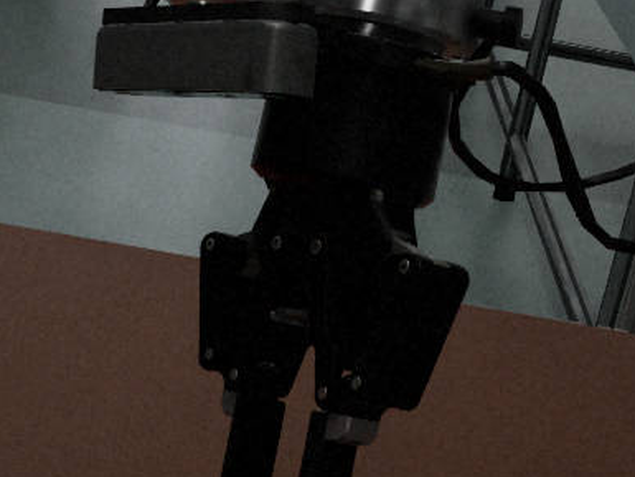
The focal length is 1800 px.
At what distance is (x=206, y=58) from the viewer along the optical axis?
2.118ft

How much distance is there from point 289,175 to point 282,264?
3.9 centimetres

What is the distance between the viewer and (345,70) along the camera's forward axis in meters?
0.69

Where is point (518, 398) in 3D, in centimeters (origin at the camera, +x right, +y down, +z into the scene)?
(15.7, 12.4, 139.7)

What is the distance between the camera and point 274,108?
0.70 metres

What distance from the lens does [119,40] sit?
692mm

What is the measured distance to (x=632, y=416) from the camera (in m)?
1.41

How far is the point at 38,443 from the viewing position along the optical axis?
119.4 centimetres

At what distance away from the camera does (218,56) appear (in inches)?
25.20

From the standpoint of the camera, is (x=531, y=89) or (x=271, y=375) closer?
(x=531, y=89)

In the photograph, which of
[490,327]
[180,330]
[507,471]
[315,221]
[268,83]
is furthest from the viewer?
[490,327]

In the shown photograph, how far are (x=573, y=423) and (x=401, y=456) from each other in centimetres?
17.1

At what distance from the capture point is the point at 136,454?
1.21 m

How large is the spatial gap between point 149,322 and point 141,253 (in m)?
0.13

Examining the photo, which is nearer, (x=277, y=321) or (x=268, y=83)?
(x=268, y=83)

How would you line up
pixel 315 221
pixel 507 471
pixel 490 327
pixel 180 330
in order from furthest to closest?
pixel 490 327
pixel 180 330
pixel 507 471
pixel 315 221

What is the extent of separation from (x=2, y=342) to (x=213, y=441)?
187 mm

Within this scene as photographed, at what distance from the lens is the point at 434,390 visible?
1.38 meters

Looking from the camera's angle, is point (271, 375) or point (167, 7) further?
point (271, 375)

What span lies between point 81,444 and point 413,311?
23.09 inches

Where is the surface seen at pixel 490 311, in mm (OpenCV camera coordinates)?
(149, 63, 1546)

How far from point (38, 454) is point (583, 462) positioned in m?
0.40

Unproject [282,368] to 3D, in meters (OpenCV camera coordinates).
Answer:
(-0.014, 0.054, 0.740)
